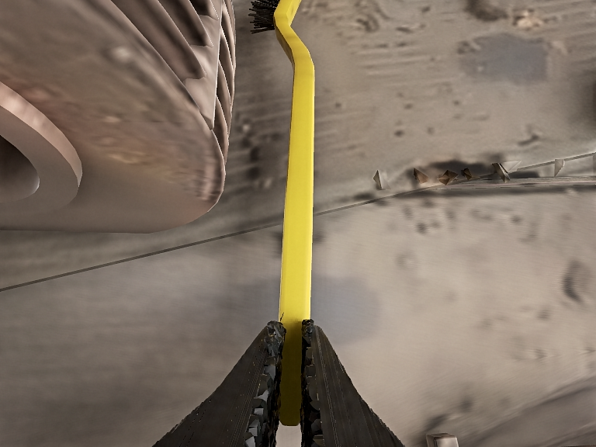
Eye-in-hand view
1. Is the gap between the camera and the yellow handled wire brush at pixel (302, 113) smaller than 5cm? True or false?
false
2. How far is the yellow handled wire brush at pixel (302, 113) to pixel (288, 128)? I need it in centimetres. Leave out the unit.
2.7
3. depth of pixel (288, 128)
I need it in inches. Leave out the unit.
5.8
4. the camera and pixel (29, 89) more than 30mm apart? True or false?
true
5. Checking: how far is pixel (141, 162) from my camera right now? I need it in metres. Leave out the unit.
0.085
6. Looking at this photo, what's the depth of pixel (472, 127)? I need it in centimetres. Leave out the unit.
15.0
